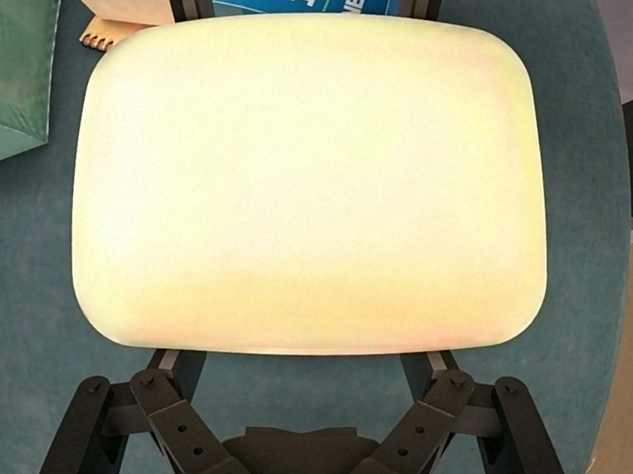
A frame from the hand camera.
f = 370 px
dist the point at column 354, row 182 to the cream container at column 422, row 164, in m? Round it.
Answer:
0.02 m
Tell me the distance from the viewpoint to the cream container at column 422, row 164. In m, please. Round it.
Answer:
0.11 m
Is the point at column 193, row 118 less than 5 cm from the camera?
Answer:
no
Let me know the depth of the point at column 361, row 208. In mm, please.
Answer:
113 mm
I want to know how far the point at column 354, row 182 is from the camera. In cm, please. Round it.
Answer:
11 cm
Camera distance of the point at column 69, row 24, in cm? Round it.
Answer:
23 cm
